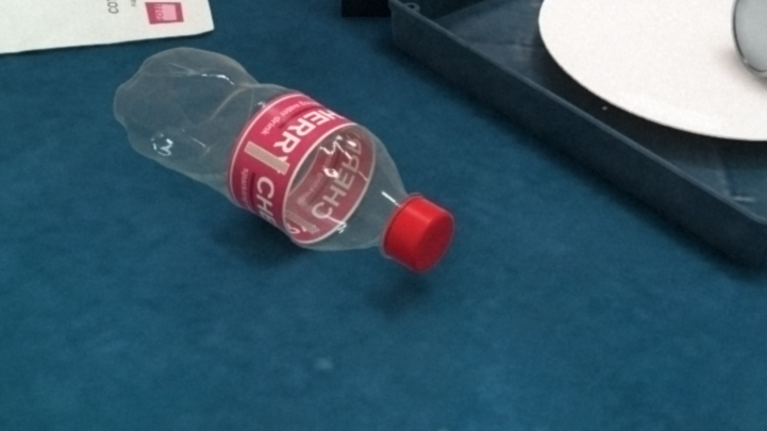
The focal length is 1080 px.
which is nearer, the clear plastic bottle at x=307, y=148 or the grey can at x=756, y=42 It looks like the clear plastic bottle is nearer.
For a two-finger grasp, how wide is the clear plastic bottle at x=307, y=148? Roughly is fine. 2 in, roughly.
